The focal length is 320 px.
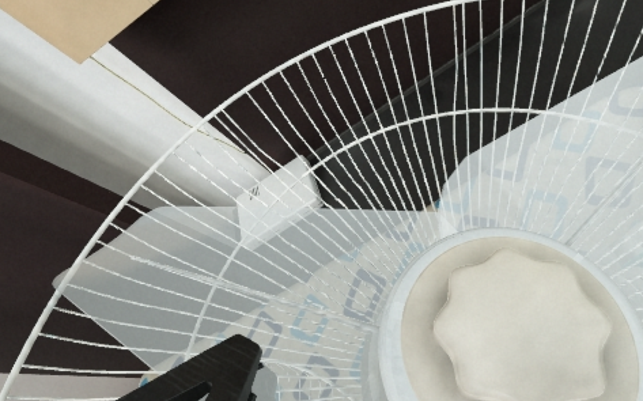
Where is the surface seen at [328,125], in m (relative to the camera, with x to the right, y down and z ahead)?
(0.032, -0.144, 0.643)

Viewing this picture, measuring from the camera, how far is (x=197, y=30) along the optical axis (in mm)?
494

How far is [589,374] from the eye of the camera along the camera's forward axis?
0.173 feet

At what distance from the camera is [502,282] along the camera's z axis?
0.219 feet

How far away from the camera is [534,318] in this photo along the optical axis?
6.0 cm

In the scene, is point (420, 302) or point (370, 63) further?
point (370, 63)

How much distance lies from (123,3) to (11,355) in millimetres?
768

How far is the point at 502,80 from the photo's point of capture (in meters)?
0.509

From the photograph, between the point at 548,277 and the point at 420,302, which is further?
the point at 420,302

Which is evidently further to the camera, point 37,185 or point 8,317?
point 8,317

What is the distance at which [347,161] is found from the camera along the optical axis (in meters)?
0.627

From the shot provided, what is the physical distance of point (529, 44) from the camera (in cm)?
51.3

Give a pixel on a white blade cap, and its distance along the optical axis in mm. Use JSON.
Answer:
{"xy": [511, 348], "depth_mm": 59}

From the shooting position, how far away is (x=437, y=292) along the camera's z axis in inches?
3.35

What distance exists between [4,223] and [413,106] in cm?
64.2

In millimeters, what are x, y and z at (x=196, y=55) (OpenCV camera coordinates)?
(-160, -205, 517)

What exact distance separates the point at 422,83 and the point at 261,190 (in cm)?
37.7

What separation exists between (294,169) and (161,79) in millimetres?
244
